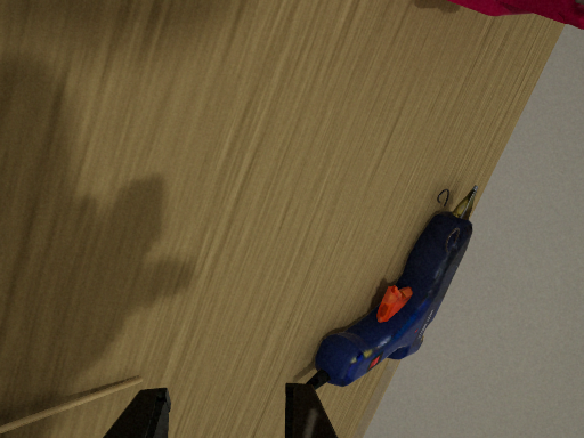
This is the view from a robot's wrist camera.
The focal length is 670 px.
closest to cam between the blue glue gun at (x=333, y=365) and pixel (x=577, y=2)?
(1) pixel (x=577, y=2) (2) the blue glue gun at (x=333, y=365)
1
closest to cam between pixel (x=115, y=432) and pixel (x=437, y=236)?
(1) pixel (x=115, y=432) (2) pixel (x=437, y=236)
1
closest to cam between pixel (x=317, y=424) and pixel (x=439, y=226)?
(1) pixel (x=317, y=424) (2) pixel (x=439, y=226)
1
